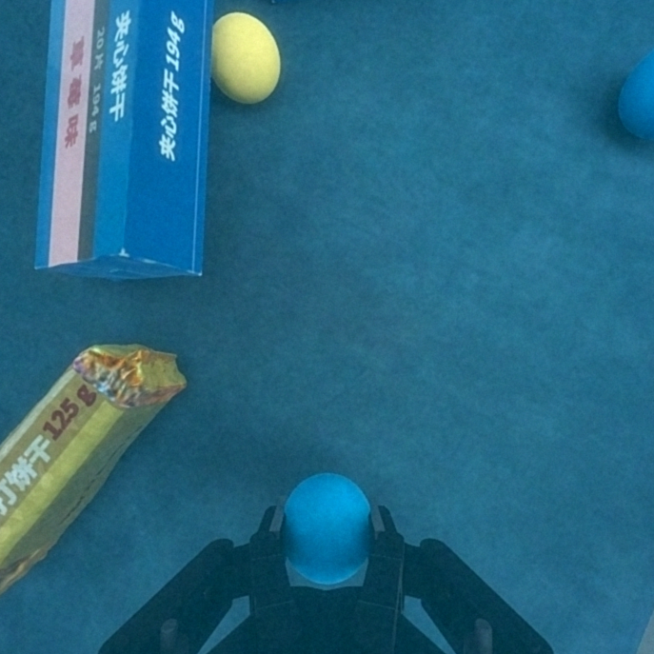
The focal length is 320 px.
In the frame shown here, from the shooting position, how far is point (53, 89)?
0.19 meters

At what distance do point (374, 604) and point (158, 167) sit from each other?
0.21 metres

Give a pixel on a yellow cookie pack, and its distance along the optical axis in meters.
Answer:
(41, 487), 0.185 meters

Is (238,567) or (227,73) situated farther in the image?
(227,73)

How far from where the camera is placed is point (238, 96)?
0.22 m

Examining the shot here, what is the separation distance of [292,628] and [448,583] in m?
0.06

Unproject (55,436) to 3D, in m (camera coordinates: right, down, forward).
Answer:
(-0.153, 0.061, 0.187)

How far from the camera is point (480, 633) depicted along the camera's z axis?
0.11m

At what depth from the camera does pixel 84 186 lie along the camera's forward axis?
6.85 inches

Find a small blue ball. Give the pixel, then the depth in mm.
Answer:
(315,550), 158 mm

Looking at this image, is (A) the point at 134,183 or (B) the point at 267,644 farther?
(A) the point at 134,183

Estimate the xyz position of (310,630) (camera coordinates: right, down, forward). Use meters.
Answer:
(-0.005, 0.096, 0.107)

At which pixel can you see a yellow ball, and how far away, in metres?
(252, 55), 0.201 metres

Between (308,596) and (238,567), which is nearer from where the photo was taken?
(308,596)

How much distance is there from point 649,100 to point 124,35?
31.8cm

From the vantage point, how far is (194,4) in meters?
0.19

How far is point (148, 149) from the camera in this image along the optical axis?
0.17 meters

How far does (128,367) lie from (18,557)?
13.3 cm

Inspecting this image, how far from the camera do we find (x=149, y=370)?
198mm

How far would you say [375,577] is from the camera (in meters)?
0.12
